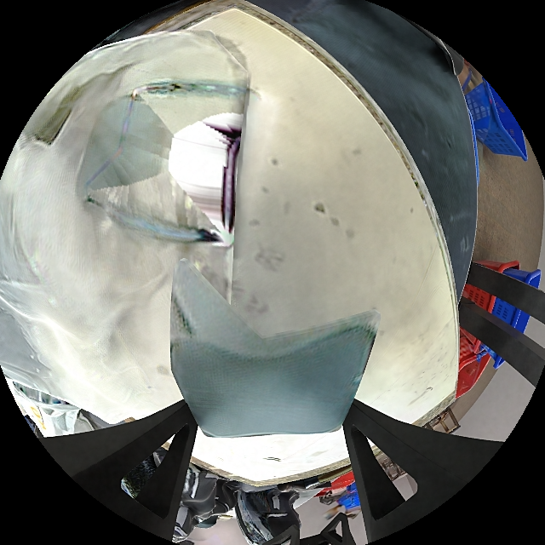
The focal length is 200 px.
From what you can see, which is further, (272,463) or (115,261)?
(272,463)

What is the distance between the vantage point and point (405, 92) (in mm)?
76

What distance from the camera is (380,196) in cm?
7.8

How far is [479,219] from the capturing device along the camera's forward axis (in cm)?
81.4

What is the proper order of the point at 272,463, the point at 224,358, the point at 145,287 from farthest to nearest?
the point at 272,463
the point at 145,287
the point at 224,358

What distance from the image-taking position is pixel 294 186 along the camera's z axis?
0.077 meters

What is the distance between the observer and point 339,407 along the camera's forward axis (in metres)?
0.068

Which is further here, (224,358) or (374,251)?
(374,251)

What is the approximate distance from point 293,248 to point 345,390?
2.48 inches

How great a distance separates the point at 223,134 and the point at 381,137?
0.073 meters

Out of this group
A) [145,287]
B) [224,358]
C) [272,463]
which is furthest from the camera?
[272,463]

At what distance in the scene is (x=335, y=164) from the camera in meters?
0.074

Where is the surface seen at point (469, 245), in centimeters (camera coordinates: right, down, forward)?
(16.6, -2.3, 10.7)

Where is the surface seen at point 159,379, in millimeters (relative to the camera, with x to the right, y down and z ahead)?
(-74, 70, 102)

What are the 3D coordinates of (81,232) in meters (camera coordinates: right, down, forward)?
(-0.091, -0.019, 0.061)

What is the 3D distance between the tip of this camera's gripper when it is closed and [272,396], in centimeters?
2.3

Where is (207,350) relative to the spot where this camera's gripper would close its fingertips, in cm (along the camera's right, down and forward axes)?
(-2.0, -4.1, -2.0)

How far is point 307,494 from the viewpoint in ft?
0.961

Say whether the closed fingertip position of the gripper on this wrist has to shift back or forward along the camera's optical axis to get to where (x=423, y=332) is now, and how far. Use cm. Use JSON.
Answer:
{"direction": "forward", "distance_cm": 2.1}

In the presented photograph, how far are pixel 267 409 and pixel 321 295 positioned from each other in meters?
0.056

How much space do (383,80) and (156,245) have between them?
17.8 centimetres

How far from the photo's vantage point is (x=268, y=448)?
131 mm

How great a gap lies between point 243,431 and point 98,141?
16.9 centimetres

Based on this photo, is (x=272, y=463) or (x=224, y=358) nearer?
(x=224, y=358)

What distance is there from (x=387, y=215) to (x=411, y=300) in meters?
0.050

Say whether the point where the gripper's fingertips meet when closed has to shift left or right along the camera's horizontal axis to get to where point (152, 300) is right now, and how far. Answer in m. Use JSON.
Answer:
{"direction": "left", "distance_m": 0.060}

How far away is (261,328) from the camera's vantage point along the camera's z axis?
0.094 m
